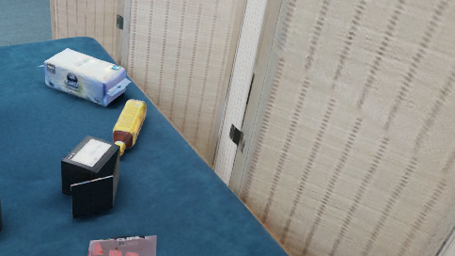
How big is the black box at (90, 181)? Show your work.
Physical size ≈ 17.5 cm
Edge pixels: (90, 135), (90, 213)
Apparent size = 213 − 135 = 78 px
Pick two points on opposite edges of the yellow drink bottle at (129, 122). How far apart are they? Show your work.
Physical size ≈ 6.5 cm
Edge pixels: (118, 118), (140, 127)
Apparent size = √((140 − 118)² + (127 − 118)²) = 24 px
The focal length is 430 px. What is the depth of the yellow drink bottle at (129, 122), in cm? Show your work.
Distance from the camera = focal length × physical size / apparent size = 430 × 6.5 / 24 = 116.5 cm
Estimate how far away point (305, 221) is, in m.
1.089
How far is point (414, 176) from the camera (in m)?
0.926
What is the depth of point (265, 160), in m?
1.046
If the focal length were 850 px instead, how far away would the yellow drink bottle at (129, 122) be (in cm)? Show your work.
Distance from the camera = focal length × physical size / apparent size = 850 × 6.5 / 24 = 230.2 cm
